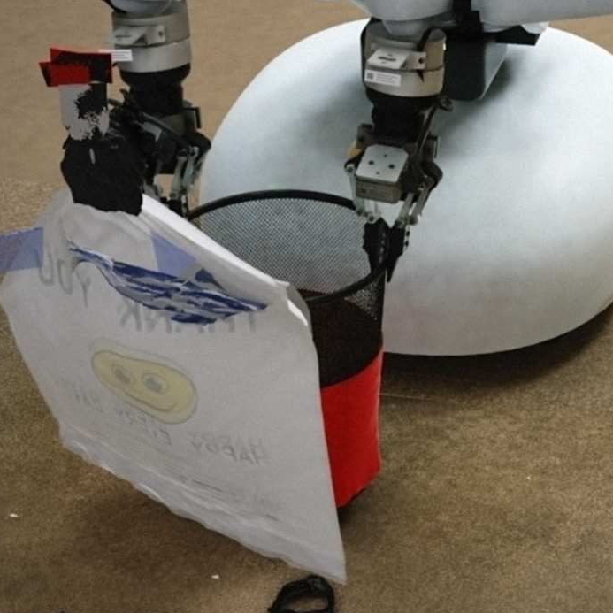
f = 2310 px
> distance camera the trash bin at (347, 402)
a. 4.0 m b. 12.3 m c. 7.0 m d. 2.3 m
d. 2.3 m
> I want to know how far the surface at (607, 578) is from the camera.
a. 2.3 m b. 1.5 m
a. 2.3 m
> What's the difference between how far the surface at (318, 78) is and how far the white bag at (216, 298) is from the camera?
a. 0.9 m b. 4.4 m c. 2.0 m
a. 0.9 m
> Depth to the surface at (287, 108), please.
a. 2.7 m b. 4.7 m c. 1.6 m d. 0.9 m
a. 2.7 m
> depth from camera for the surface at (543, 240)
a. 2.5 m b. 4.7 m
a. 2.5 m
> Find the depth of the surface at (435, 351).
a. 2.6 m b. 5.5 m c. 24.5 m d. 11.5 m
a. 2.6 m
